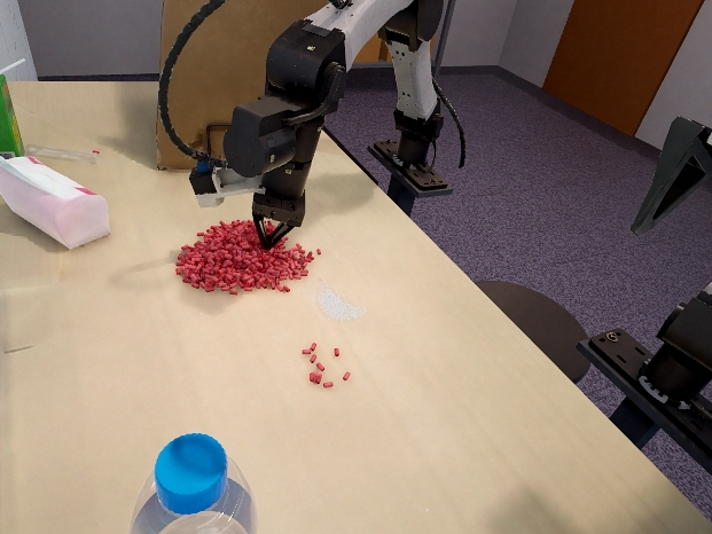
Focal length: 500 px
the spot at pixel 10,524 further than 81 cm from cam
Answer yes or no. no
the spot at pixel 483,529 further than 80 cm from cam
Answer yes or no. no
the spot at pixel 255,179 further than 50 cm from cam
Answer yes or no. yes
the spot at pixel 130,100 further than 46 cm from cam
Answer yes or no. yes
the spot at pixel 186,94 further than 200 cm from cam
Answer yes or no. no
